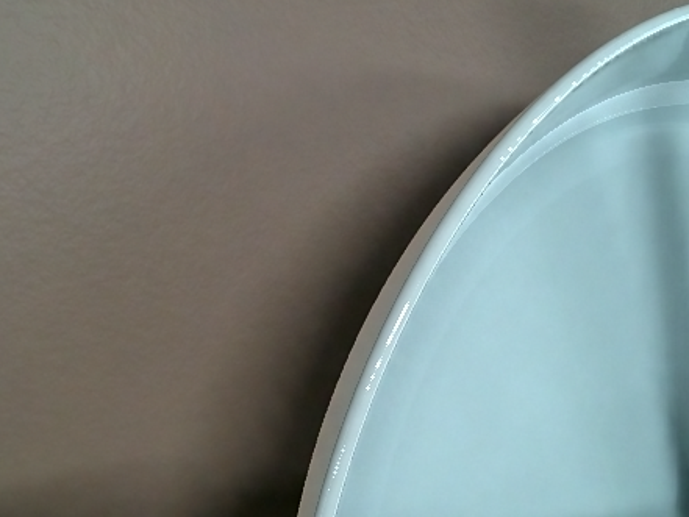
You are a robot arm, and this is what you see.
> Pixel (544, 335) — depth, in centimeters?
12 centimeters
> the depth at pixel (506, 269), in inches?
4 inches
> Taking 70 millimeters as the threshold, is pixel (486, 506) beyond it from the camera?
yes
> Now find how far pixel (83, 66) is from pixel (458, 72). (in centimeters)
7 centimeters
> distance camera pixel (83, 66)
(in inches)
4 inches
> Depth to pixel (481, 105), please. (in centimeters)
14 centimeters
